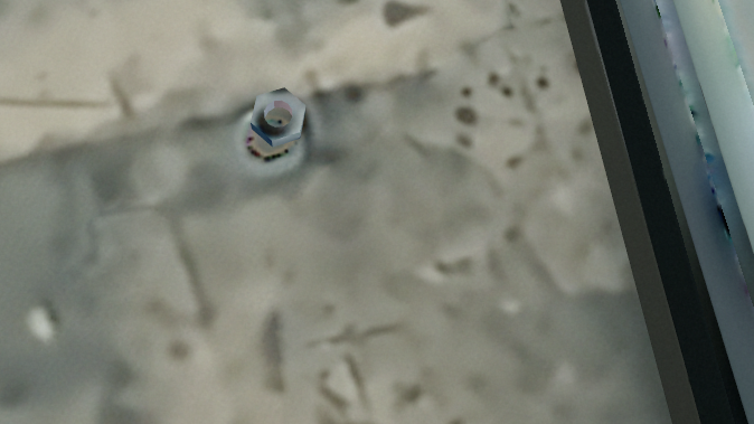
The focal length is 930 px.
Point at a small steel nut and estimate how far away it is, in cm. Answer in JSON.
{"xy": [282, 134], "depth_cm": 29.1}
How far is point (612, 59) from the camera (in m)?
0.26
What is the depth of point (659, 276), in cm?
24.4
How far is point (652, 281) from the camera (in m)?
0.25
